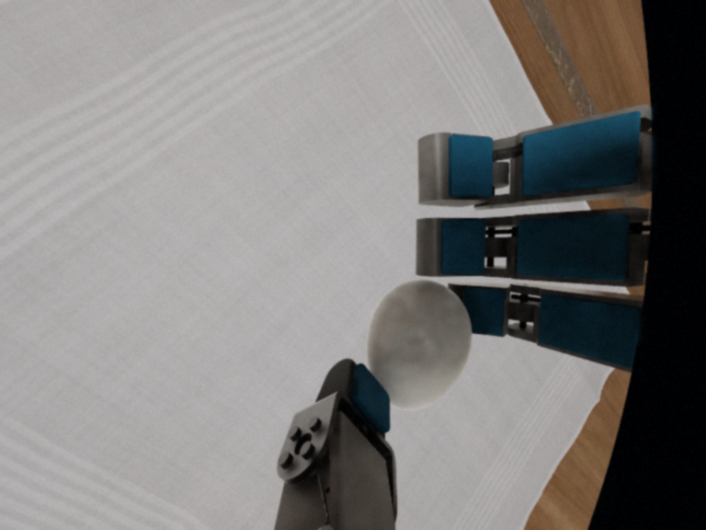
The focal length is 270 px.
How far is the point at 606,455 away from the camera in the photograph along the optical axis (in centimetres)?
24.3

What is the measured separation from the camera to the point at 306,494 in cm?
6.7

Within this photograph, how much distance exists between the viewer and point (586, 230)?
3.65 inches

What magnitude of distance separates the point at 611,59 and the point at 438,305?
0.965 ft

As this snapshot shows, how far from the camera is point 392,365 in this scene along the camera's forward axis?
10.8cm

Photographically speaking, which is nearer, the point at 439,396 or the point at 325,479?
the point at 325,479

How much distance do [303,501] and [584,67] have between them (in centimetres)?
33.1

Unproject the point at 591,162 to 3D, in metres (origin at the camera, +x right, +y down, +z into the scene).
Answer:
(0.080, -0.034, 0.089)

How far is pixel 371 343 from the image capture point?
11.8 cm

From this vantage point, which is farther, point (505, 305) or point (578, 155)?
point (505, 305)

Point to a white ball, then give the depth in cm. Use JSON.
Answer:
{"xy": [422, 362], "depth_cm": 10.4}

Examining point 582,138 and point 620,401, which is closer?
point 582,138

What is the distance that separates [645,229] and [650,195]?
0.254 m

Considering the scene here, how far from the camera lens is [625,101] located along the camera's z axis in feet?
0.782

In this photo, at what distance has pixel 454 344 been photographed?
4.15 inches

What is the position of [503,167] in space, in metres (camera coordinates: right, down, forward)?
(0.062, -0.040, 0.111)

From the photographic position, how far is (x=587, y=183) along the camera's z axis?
90mm

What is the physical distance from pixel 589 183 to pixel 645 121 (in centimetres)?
2.5
